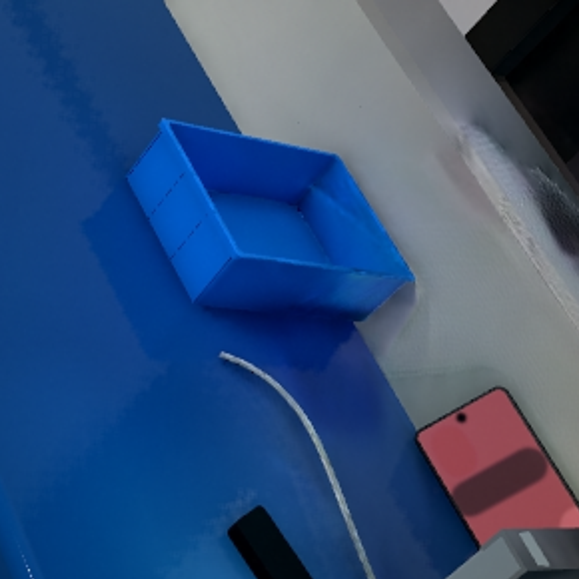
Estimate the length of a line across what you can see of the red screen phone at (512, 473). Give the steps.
Physical span ≈ 7.5 cm
Opposite edges: (453, 509), (547, 453)
Span in the image = √((547 − 453)² + (509 − 453)²) = 109 px
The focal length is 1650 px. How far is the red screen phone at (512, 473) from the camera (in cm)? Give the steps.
Distance = focal length × physical span ÷ span in the image = 1650 × 7.5 ÷ 109 = 113.5 cm
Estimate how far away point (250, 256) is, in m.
1.101
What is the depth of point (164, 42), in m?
1.366
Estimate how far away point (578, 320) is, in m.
1.143
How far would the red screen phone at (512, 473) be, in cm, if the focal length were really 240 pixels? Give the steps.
Distance = focal length × physical span ÷ span in the image = 240 × 7.5 ÷ 109 = 16.5 cm
